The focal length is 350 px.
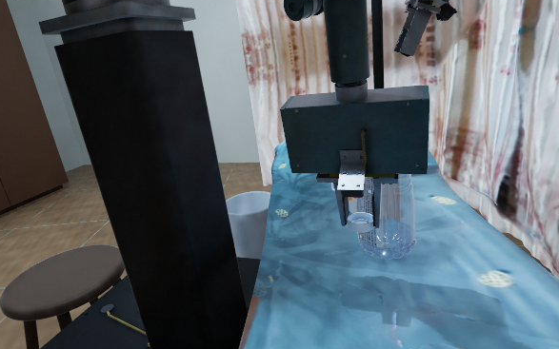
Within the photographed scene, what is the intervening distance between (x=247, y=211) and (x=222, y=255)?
2.283 feet

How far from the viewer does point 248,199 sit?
1.274 meters

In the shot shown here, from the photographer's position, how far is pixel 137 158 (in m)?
0.463

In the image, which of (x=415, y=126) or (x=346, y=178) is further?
(x=346, y=178)

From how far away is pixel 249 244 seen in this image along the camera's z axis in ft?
3.733

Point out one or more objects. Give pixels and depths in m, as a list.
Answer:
- stool (93, 275): 0.885 m

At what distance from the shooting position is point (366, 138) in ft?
1.219

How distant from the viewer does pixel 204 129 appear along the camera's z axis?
53.8cm

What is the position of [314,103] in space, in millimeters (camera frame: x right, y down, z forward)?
(38, -77, 380)

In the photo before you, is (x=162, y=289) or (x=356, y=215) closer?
(x=356, y=215)

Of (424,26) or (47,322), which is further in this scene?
(47,322)

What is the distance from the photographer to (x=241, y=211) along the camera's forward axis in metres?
1.275

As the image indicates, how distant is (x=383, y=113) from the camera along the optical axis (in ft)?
1.156

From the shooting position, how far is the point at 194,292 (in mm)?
524

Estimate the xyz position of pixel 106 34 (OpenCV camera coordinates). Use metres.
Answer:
(-0.212, -0.171, 0.421)

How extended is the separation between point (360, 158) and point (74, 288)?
80.2 cm

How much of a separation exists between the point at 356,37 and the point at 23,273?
3.489 feet

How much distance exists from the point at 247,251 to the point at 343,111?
0.867m
